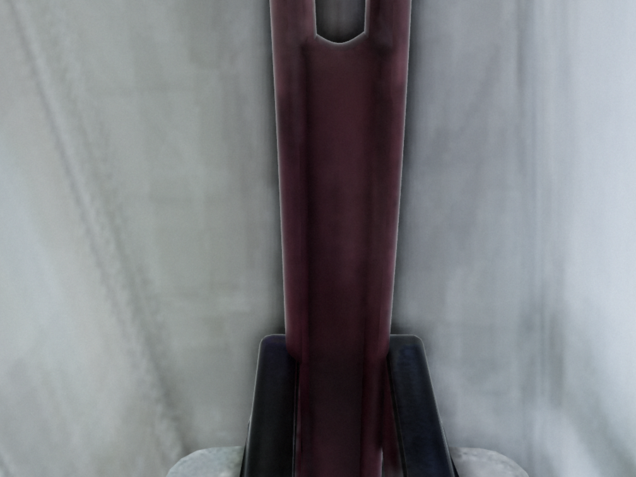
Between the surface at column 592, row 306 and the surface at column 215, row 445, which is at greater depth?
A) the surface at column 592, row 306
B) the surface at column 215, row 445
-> B
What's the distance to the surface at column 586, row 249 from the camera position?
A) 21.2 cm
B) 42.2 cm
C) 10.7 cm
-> C
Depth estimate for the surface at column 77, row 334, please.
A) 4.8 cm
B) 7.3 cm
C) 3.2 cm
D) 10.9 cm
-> D
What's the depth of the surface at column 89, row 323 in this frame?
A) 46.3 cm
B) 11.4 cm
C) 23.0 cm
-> B
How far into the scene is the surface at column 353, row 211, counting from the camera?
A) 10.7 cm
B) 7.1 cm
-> A
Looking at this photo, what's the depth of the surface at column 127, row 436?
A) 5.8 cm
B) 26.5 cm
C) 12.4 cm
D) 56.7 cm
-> C
